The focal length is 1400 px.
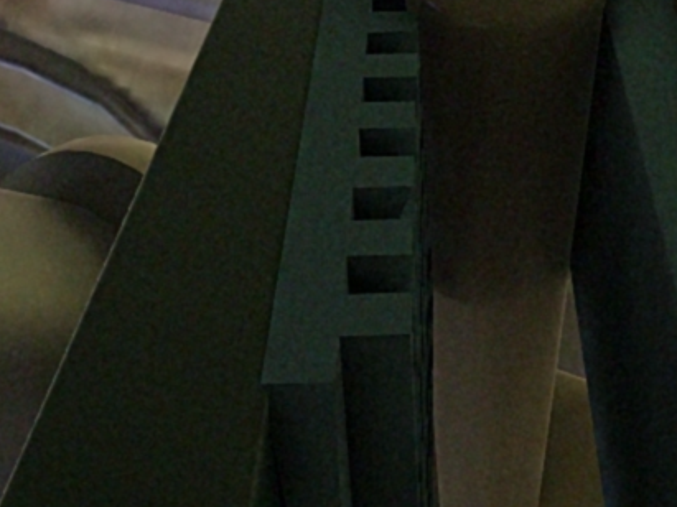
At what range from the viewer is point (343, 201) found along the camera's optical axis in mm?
46

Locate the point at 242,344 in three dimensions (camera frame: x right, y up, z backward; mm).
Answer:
(-3, -3, -40)

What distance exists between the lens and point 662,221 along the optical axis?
0.149 ft

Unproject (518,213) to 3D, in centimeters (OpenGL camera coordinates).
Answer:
(0.9, 0.2, -7.0)

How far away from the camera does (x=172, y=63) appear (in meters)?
0.276

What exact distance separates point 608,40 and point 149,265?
0.95 inches

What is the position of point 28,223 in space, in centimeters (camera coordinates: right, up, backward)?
(-3.0, 0.3, -14.1)

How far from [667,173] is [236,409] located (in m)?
0.018

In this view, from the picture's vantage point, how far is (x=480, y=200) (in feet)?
0.226

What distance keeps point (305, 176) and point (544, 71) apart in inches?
0.62

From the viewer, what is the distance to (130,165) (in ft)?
0.502

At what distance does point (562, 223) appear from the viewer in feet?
0.242

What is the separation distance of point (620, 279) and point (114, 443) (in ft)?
0.086

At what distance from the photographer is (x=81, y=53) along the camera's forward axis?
289 mm

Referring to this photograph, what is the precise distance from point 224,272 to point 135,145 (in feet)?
0.385

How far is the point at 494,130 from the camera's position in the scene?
0.206 feet

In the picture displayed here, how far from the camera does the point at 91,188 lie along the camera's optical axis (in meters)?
0.155
